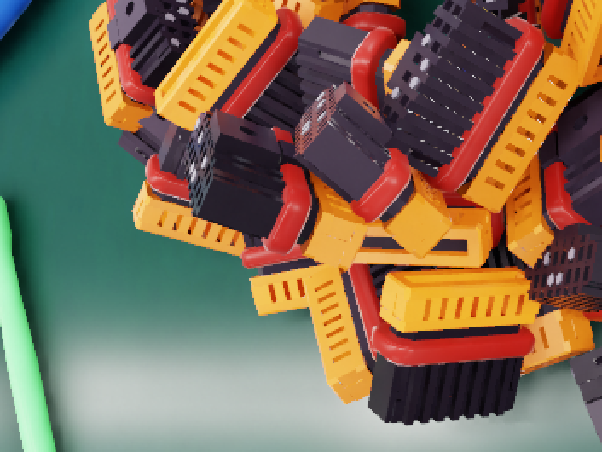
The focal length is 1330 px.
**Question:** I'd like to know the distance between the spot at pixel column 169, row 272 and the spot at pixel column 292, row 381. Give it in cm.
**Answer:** 5.1 cm

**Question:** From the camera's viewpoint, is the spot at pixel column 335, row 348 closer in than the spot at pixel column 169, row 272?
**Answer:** yes

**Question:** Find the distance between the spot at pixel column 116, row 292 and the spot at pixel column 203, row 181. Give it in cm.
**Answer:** 13.8 cm

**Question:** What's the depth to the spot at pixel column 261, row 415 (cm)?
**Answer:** 33.7 cm

